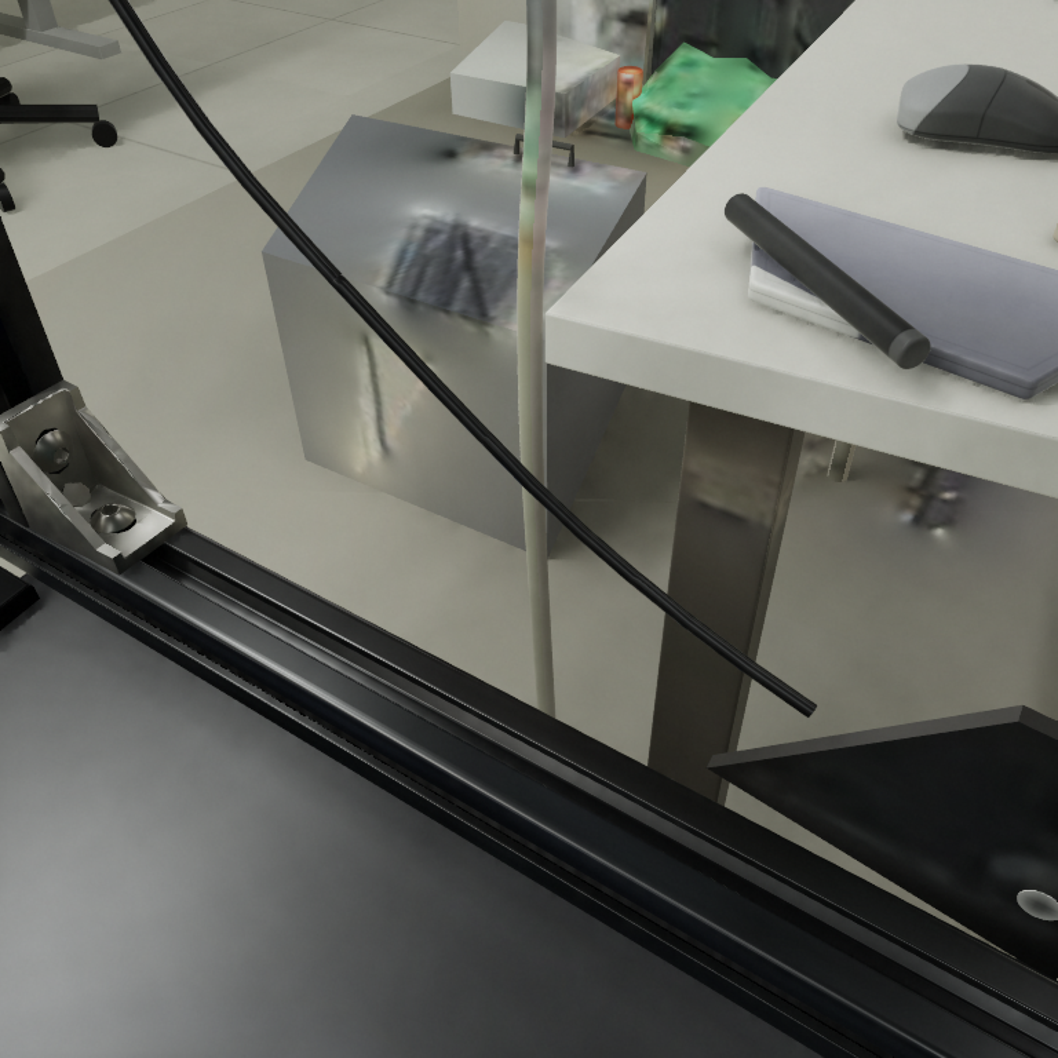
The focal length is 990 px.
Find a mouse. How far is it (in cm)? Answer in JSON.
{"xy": [965, 105], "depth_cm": 61.4}
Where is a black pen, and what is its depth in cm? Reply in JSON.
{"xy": [788, 247], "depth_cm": 48.2}
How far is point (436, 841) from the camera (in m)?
0.180
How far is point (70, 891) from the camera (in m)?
0.173
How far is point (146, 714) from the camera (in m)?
0.202
